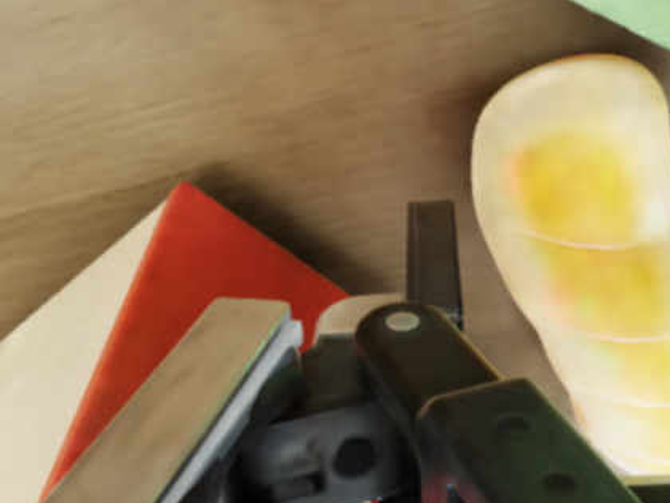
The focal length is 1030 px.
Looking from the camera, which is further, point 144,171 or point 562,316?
point 144,171

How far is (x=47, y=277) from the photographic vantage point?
22.9 centimetres

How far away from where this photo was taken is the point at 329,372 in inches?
4.92

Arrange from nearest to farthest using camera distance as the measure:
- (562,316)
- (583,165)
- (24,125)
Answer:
(583,165)
(562,316)
(24,125)

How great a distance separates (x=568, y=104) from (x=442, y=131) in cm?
3.2

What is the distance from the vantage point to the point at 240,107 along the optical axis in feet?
0.595

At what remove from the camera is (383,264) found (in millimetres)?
205

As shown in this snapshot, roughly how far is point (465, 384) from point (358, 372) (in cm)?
1.8

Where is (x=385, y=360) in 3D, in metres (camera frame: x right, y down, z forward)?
(0.006, 0.012, 0.116)

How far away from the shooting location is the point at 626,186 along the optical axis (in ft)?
0.497

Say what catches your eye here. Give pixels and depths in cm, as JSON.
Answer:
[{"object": "yellow bread roll toy", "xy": [642, 329], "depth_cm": 17.0}]

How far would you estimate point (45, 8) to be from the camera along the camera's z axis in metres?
0.174

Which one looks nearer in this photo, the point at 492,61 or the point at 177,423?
the point at 177,423

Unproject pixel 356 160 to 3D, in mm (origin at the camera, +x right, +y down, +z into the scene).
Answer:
(4, -16, 185)

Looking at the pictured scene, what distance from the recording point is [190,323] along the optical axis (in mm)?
170

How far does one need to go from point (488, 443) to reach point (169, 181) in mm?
119

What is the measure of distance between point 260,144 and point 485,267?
0.050 metres

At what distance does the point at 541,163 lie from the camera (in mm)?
150
